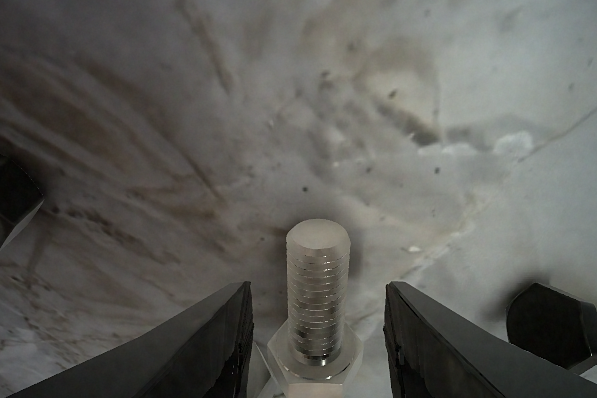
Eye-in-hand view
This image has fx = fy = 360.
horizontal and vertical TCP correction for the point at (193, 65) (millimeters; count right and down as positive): [-25, -53]
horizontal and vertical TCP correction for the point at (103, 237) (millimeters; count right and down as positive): [-57, -10]
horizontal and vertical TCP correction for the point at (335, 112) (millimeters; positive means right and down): [+3, -44]
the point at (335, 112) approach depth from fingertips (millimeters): 8
